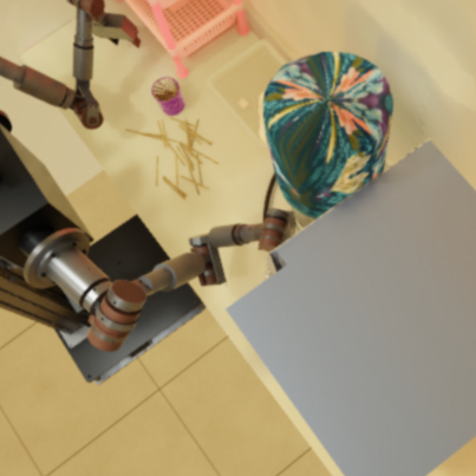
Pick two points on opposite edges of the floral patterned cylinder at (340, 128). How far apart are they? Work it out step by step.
Real span ≈ 28.0 cm
Edges: (268, 148), (392, 115)
Apparent span = √((392 - 268)² + (148 - 115)²) = 128 px
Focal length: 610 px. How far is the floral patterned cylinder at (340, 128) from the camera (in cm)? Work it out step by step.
Distance = focal length · real span / apparent span = 610 · 28.0 / 128 = 133.4 cm
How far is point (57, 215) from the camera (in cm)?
148.0
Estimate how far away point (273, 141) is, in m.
1.294
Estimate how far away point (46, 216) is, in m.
1.457
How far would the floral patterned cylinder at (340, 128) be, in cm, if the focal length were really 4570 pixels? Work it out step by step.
Distance = focal length · real span / apparent span = 4570 · 28.0 / 128 = 999.7 cm
